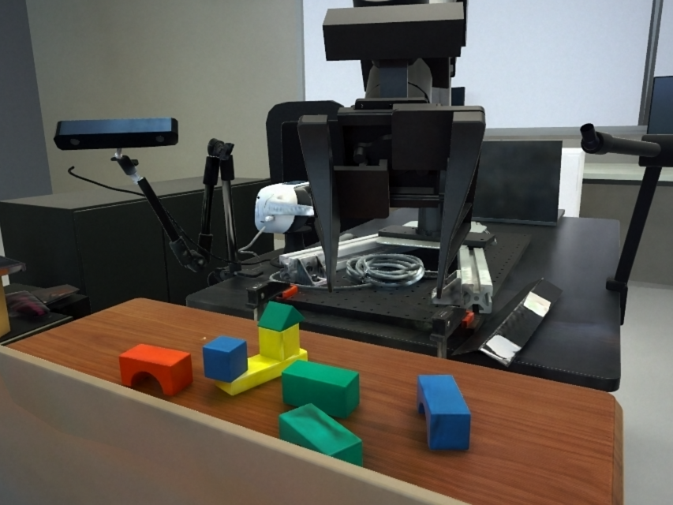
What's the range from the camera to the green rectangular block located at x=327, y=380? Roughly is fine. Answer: Depth: 42 cm.
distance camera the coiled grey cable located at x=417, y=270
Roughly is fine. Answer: Maybe 83 cm.
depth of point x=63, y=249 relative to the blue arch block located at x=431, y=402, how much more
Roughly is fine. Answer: I'd say 140 cm.
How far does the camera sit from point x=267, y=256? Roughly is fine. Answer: Point x=267, y=256 sits about 209 cm away.
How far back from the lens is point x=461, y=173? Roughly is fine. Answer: Somewhere near 35 cm.
